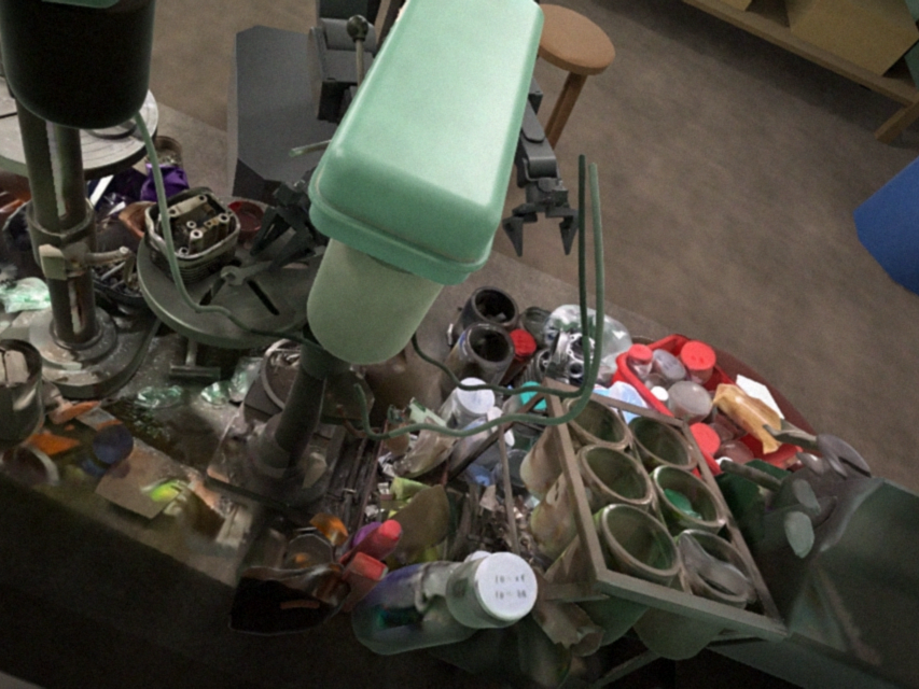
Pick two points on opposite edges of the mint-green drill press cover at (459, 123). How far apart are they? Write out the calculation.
True size ≈ 16.1 cm
Endpoints: (356, 93), (517, 141)
Apparent size = √((517 - 356)² + (141 - 93)²) = 168 px
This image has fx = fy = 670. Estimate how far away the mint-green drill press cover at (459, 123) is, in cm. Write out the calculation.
Depth = focal length · true size / apparent size = 670 · 16.1 / 168 = 64.2 cm
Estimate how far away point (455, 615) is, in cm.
103.6
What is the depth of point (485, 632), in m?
1.11
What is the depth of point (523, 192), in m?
2.19
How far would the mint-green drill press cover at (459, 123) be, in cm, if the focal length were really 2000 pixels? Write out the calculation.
Depth = focal length · true size / apparent size = 2000 · 16.1 / 168 = 191.7 cm
